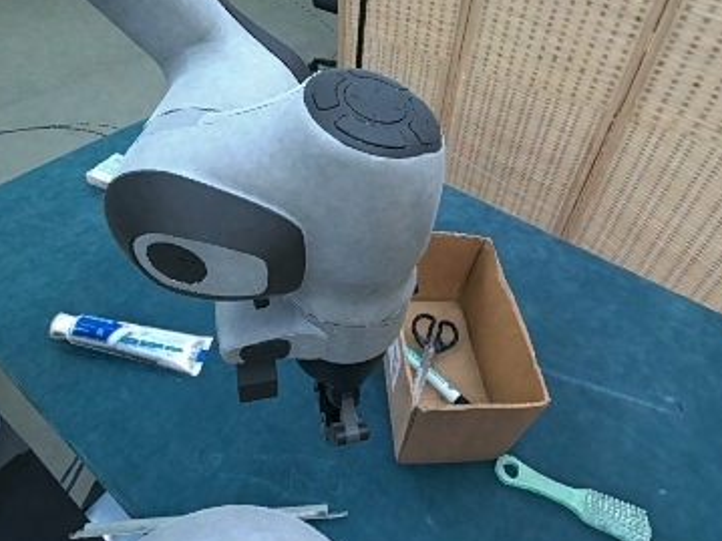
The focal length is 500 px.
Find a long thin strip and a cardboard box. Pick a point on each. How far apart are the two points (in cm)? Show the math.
Long thin strip: pixel (129, 523), depth ≈ 49.5 cm
Cardboard box: pixel (477, 314), depth ≈ 67.6 cm
Offset in the image plane ≈ 41.9 cm
Depth offset = 67.6 − 49.5 = 18.1 cm
Straight-line distance = √(offset in the image plane² + depth offset²) = √(41.9² + 18.1²) = 45.6 cm
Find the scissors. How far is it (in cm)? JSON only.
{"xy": [425, 361], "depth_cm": 64.3}
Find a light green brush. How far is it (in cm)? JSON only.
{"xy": [616, 517], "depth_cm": 51.8}
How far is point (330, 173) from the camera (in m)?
0.223
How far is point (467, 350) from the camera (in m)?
0.681
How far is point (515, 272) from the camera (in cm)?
80.5
